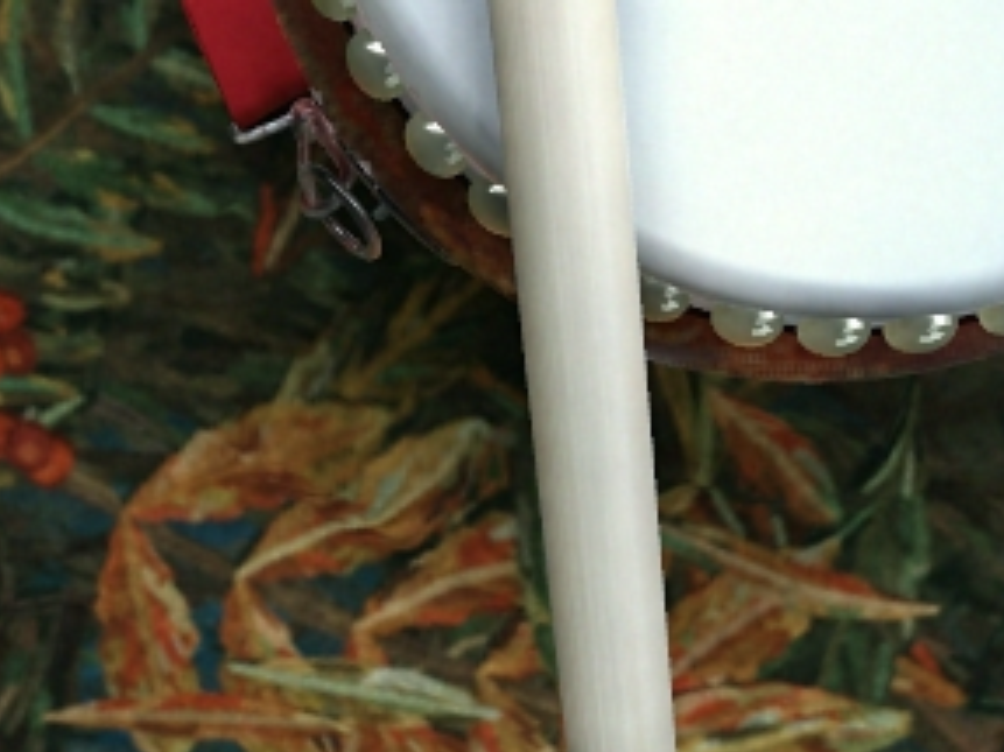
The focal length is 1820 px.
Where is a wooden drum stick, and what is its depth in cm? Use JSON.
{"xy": [564, 183], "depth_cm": 22.8}
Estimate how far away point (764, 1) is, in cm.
23.8
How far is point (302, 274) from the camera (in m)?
0.360
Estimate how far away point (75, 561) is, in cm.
37.2
